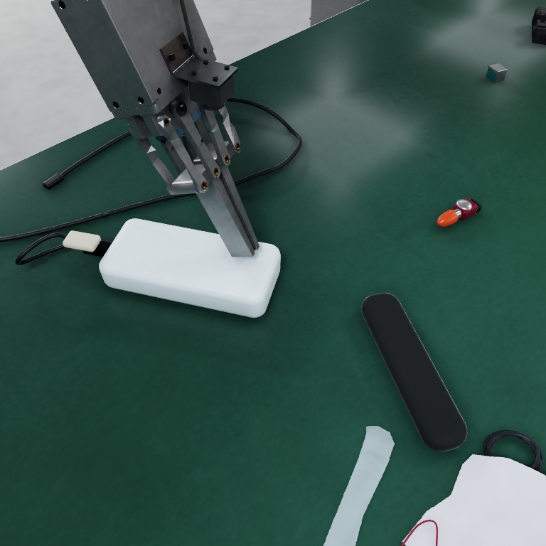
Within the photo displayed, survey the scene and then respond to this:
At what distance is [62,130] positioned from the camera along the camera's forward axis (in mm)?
1995

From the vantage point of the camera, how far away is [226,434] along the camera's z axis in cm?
44.0

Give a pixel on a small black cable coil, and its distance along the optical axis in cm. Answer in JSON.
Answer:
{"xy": [495, 435], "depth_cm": 43.2}

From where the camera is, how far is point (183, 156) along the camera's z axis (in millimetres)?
421

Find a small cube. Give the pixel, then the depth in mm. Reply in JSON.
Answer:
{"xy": [500, 72], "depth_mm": 754}

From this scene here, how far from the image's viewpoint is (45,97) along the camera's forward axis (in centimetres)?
212.9

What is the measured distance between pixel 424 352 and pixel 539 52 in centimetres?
55.7

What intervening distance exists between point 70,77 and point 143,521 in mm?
2124

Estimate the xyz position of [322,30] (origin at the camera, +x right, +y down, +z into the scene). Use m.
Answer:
(0.070, -0.343, 0.860)

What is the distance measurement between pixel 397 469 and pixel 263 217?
0.907 ft

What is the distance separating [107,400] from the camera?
45.9 cm

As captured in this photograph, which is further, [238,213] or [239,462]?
[238,213]

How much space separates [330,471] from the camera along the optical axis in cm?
42.0

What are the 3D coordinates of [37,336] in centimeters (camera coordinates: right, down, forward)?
(-19.4, 5.2, 49.9)

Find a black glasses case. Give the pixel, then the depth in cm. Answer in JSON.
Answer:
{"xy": [419, 390], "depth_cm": 44.4}

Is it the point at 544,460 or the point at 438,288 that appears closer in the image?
the point at 544,460

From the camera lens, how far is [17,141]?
1.96 metres

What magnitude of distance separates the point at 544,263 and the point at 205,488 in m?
0.36

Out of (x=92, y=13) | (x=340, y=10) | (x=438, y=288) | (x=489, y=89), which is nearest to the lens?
(x=92, y=13)

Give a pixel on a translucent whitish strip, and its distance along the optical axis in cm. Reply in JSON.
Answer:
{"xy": [377, 447], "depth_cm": 42.2}

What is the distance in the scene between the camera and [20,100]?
2117 millimetres
